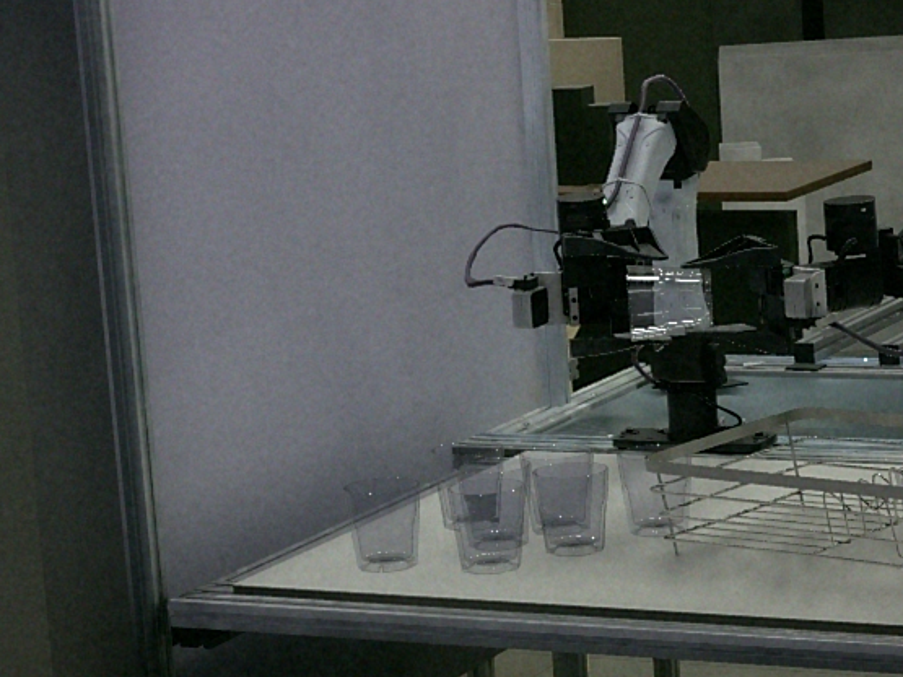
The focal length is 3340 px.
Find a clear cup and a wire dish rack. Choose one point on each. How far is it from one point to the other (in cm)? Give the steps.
Clear cup: at (676, 311), depth ~ 360.8 cm
Wire dish rack: at (885, 492), depth ~ 334.9 cm
Gap across the image ~ 27.3 cm
Depth gap = 360.8 - 334.9 = 25.9 cm
Total distance = sqrt(gap across the image**2 + depth gap**2) = sqrt(27.3**2 + 25.9**2) = 37.6 cm
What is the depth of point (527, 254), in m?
4.451
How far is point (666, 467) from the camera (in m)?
3.528
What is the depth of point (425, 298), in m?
4.197
